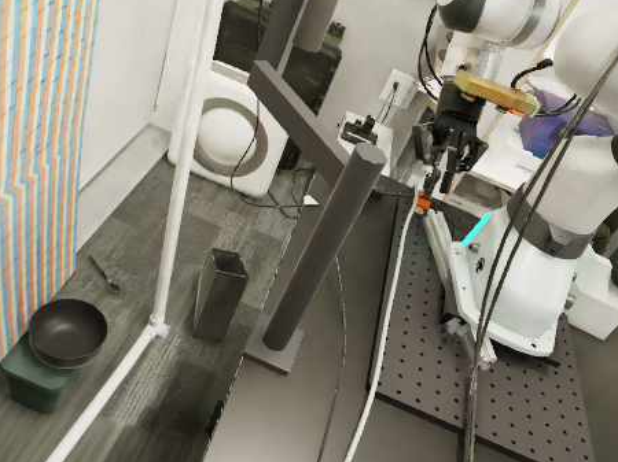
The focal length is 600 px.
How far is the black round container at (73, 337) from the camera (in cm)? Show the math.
Real span ≈ 18.0 cm
Edge pixels: (29, 333), (106, 333)
Span in pixels = 106 - 29 = 77 px
Distance from the camera = focal length * real span / span in pixels = 600 * 18.0 / 77 = 140.3 cm
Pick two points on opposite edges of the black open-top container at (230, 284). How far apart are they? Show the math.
Real span ≈ 29.9 cm
Edge pixels: (204, 339), (233, 251)
Span in pixels = sqrt((233 - 204)^2 + (339 - 251)^2) = 93 px
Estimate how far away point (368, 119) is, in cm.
225.1
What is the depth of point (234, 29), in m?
2.297
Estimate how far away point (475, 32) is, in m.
0.858
